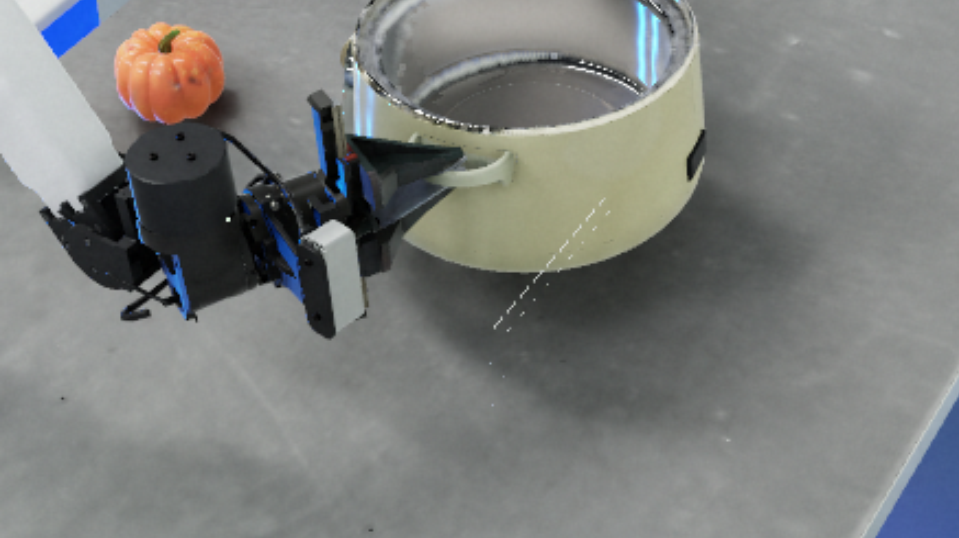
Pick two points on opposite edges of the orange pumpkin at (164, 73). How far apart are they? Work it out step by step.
Real span ≈ 8.1 cm
Edges: (114, 73), (223, 73)
Span in the image = 223 - 114 = 109 px
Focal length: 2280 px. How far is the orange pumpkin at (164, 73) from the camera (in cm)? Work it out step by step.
Distance from the camera = focal length · real span / span in the image = 2280 · 8.1 / 109 = 169.4 cm
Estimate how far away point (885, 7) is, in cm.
189.2
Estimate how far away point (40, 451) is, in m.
1.488
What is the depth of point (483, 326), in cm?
158.8
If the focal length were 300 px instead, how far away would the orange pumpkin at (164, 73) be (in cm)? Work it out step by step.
Distance from the camera = focal length · real span / span in the image = 300 · 8.1 / 109 = 22.3 cm
